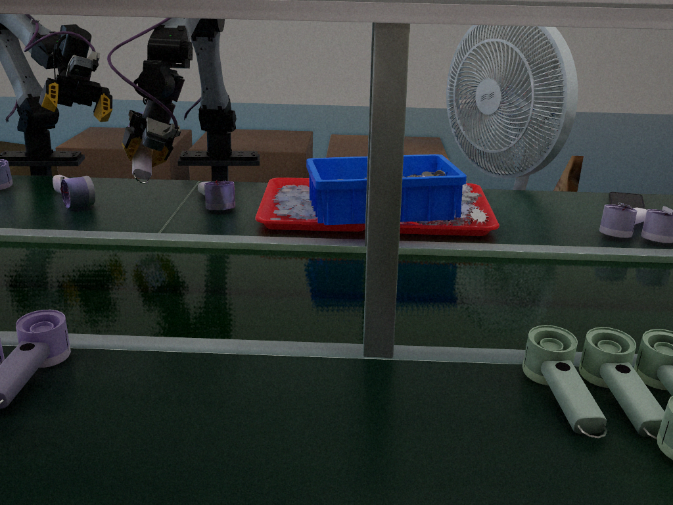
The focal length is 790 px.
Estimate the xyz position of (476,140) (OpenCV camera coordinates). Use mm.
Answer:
(357, -285, 2003)

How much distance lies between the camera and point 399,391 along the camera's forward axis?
1004 mm

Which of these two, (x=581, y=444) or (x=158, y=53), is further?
(x=158, y=53)

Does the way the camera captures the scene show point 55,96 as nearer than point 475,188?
Yes

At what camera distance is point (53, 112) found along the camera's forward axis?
6.499 feet

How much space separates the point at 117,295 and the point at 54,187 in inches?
24.27

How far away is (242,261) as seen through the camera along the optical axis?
4.788 feet

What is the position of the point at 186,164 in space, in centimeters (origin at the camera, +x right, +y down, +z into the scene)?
(-38.6, -22.8, 203.5)

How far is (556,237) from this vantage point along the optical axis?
1585 mm

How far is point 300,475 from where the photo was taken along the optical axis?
837 mm

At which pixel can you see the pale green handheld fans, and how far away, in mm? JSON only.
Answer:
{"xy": [654, 363], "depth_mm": 1010}

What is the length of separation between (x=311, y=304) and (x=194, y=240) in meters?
0.348

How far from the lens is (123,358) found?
107.3 cm

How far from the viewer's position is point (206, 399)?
0.977m

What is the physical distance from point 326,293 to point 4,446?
0.590m

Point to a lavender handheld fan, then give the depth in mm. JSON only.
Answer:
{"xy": [223, 192], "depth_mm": 1671}

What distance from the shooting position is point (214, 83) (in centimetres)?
192.9

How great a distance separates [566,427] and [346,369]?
11.40 inches
